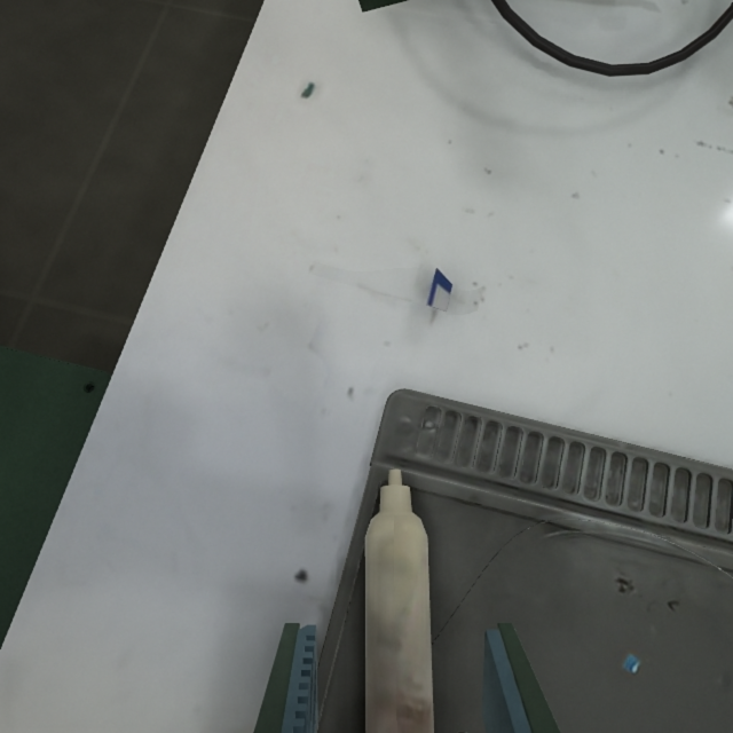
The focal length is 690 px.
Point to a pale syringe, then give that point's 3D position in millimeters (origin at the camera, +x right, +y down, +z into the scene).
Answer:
(404, 692), at (10, 82, 173)

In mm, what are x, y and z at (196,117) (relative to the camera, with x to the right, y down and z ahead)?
(-284, -416, 1152)

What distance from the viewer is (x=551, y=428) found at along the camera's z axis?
0.697 feet

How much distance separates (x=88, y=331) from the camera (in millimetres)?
1021

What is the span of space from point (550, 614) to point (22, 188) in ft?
3.767

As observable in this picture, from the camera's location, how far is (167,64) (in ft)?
3.905

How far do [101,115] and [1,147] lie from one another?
0.551ft

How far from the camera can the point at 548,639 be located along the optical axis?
194 mm

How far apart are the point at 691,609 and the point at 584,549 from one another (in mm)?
33

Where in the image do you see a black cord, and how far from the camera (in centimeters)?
(608, 71), 24.1 centimeters

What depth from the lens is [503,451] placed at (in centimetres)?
21.0

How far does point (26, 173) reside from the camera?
111.6 cm

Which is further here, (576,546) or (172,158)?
(172,158)

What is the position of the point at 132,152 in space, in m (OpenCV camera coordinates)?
(-0.383, -0.349, 1.129)

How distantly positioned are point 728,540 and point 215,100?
3.749 feet

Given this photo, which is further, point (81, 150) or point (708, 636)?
point (81, 150)

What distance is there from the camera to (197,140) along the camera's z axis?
113.6 centimetres

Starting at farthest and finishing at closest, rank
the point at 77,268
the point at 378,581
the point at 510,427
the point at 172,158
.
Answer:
the point at 172,158
the point at 77,268
the point at 510,427
the point at 378,581

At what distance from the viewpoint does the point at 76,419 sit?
71.5 centimetres
